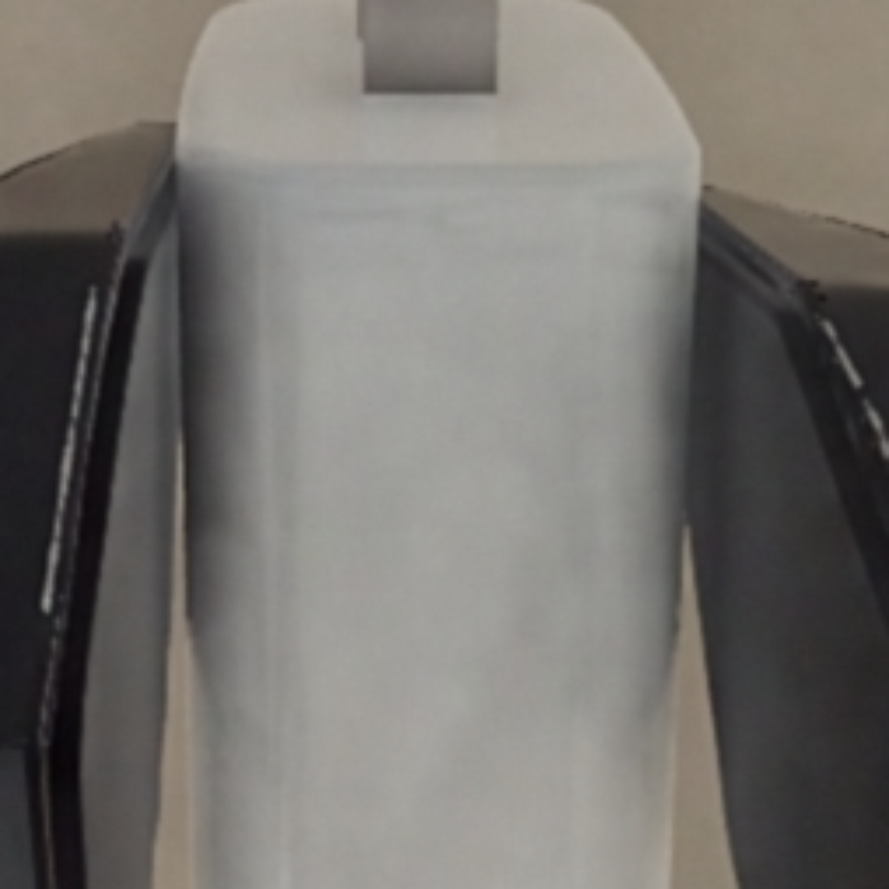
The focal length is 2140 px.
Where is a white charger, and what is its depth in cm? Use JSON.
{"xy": [397, 358], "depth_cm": 8.9}
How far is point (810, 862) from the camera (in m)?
0.076
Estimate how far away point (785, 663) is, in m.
0.080
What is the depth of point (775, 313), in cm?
8.1
